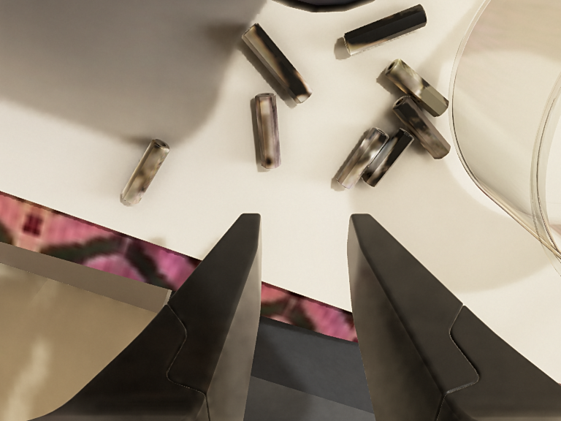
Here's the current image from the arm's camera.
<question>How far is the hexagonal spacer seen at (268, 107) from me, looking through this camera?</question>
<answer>153 mm.</answer>
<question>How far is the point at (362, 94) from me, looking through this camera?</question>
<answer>157 mm.</answer>
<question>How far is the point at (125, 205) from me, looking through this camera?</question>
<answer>174 mm.</answer>
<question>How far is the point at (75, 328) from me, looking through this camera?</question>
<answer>930 mm.</answer>
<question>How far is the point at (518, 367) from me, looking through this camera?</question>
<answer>64 mm.</answer>
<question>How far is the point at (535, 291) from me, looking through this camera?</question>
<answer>188 mm.</answer>
